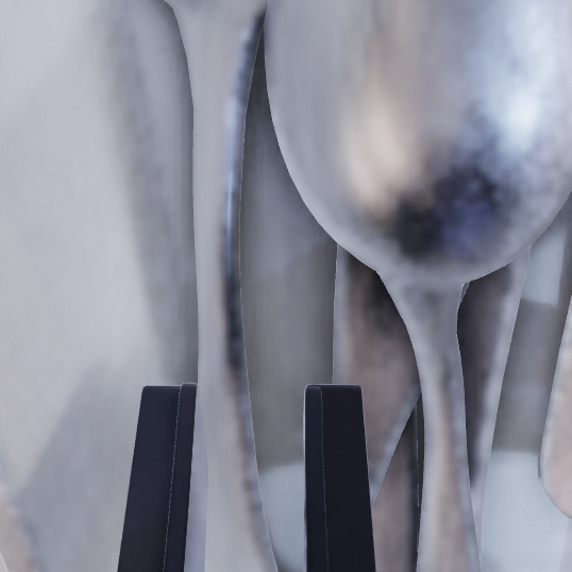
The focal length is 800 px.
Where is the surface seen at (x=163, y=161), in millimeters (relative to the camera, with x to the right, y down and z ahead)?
(-17, -18, 113)

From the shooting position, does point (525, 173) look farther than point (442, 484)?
No

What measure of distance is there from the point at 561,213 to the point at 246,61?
0.156 ft

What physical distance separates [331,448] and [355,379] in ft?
0.094

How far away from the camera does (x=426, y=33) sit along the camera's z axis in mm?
76

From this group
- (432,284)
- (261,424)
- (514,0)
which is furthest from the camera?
(261,424)

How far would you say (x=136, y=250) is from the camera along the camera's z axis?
0.385ft

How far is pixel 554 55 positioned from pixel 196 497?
0.062 meters

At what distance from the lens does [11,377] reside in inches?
3.58

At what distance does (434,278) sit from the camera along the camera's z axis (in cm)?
9.3

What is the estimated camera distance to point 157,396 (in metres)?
0.098

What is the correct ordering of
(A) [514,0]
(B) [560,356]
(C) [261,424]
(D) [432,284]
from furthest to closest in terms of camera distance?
(C) [261,424] → (B) [560,356] → (D) [432,284] → (A) [514,0]

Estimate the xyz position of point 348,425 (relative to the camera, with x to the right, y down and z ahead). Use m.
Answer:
(0.007, 0.016, 0.094)

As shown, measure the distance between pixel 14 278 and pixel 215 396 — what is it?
0.132ft

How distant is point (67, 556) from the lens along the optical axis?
0.107 meters

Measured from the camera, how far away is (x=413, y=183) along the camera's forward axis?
0.274 feet

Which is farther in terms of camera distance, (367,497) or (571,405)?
(571,405)

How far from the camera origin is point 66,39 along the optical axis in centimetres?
9.5

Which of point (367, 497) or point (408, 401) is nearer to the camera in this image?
point (367, 497)

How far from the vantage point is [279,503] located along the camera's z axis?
150 mm

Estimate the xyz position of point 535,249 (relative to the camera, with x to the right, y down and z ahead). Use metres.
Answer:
(0.035, -0.005, 0.113)

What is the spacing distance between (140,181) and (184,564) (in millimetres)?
55
